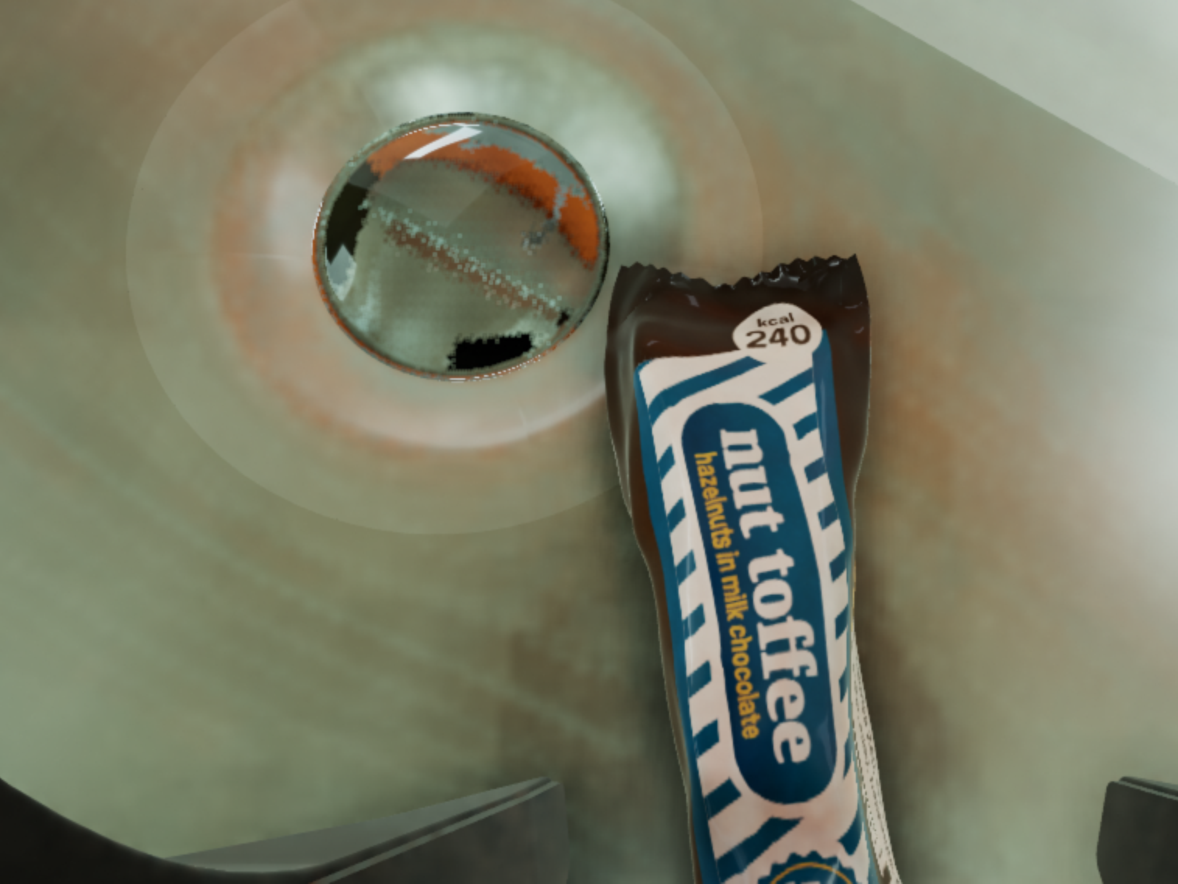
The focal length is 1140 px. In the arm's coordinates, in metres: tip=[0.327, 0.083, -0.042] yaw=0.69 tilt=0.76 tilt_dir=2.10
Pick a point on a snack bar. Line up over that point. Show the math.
Snack bar: pixel (752, 377)
Spot straight below the gripper: (826, 812)
Offset right in the image ≈ -0.008 m
Offset up in the image ≈ 0.049 m
Image right, in the arm's axes = (cos(yaw), sin(yaw)) = (cos(0.69), sin(0.69)) = (0.771, 0.637)
Image up, in the arm's axes = (-sin(yaw), cos(yaw)) = (-0.637, 0.771)
Move = offset right × image right + offset up × image up = -0.008 × (0.771, 0.637) + 0.049 × (-0.637, 0.771) = (-0.037, 0.033) m
Target = tip + move = (0.327, 0.083) + (-0.037, 0.033) = (0.290, 0.116) m
Distance to move = √((-0.037)² + 0.033²) = 0.050 m
Already lined up (within 0.02 m)? 0.050 ≥ 0.02, so no
